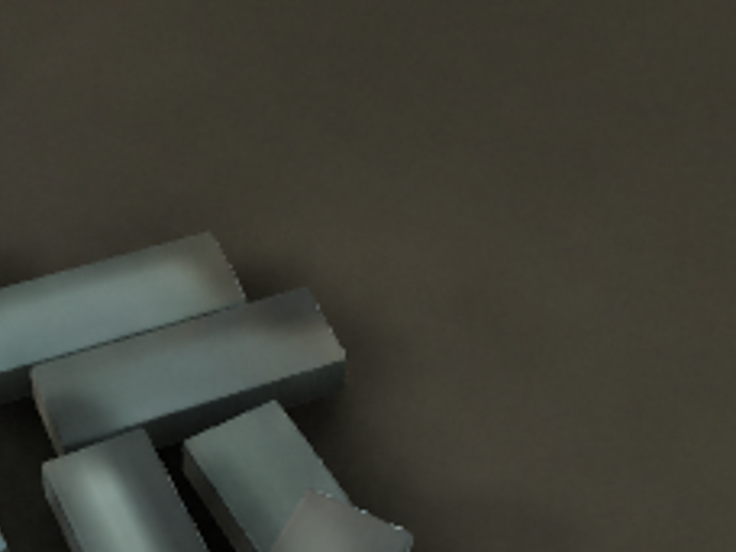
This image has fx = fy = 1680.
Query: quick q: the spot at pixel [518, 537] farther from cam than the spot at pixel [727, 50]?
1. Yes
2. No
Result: 2
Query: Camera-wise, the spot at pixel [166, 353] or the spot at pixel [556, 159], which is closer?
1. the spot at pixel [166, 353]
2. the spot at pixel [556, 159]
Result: 1
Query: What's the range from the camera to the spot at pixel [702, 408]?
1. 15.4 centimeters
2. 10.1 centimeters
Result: 1
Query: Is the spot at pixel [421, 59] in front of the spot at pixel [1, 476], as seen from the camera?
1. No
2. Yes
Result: 1
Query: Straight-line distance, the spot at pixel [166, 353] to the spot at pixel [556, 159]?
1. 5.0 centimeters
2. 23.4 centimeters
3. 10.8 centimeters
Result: 1
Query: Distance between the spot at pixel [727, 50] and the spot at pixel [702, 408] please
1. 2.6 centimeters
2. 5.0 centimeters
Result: 2
